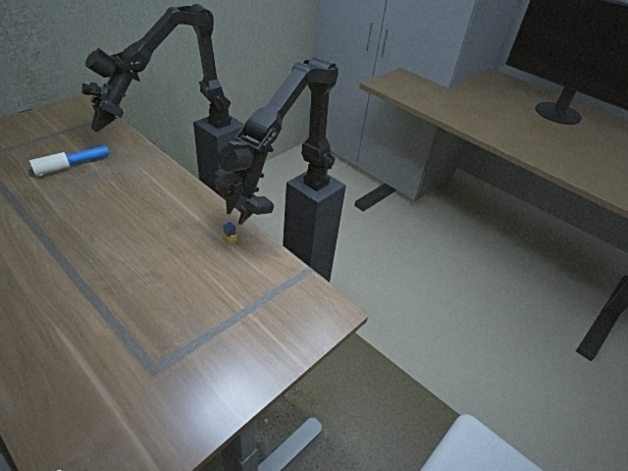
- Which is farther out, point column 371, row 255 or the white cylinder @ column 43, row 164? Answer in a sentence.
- Between point column 371, row 255 and the white cylinder @ column 43, row 164, the greater distance from the camera belongs to point column 371, row 255.
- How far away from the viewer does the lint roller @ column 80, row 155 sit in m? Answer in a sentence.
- Measured from the camera, the lint roller @ column 80, row 155 is 1.40 m away.
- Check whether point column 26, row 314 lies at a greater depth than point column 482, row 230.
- Nope
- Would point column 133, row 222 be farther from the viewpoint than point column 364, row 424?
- Nope
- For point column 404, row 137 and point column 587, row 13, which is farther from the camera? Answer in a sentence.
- Out of point column 404, row 137 and point column 587, row 13, the one further from the camera is point column 404, row 137.
